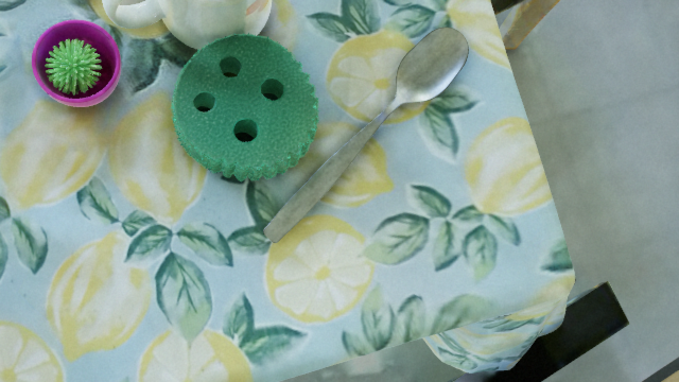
range to the green spiky ball at (73, 72): 24 in
range to the round green sponge at (277, 146): 24 in
range to pixel (411, 127): 26 in
